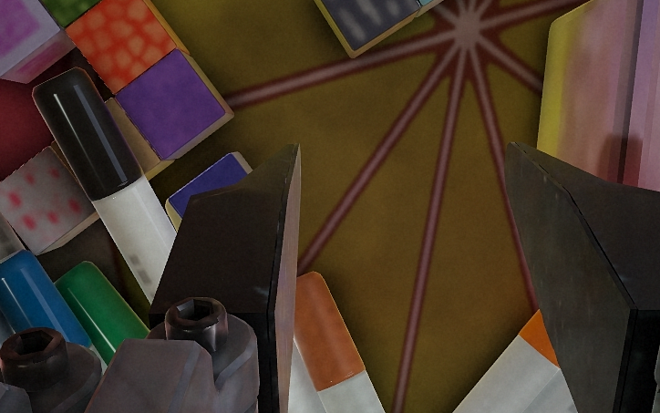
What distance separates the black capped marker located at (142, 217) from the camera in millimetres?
roughly 197 millimetres

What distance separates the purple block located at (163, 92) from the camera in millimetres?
roughly 205 millimetres

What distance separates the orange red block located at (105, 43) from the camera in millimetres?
roughly 204 millimetres

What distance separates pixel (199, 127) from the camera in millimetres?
roughly 205 millimetres

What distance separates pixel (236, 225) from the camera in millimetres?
roughly 94 millimetres

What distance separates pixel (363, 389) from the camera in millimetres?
roughly 212 millimetres

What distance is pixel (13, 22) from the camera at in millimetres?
roughly 203 millimetres

